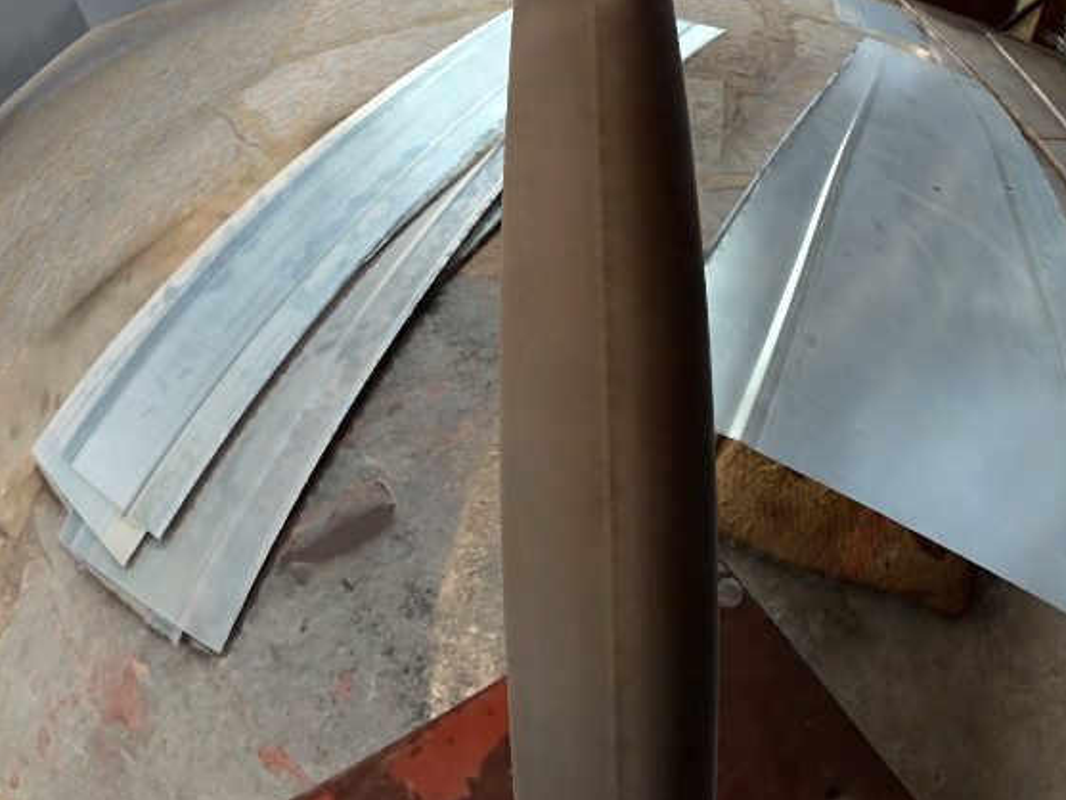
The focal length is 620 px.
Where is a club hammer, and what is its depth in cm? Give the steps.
Position in the image: (645, 433)
Opposite edges: (501, 537), (717, 533)
Span in pixels = √((717 - 501)² + (537 - 533)²) = 216 px
Actual span ≈ 3.3 cm
Depth = focal length · actual span / span in pixels = 620 · 3.3 / 216 = 9.5 cm
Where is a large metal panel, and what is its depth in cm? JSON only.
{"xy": [896, 362], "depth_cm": 22.9}
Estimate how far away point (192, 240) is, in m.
0.753
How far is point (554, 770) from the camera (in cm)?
8.3
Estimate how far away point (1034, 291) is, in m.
0.307
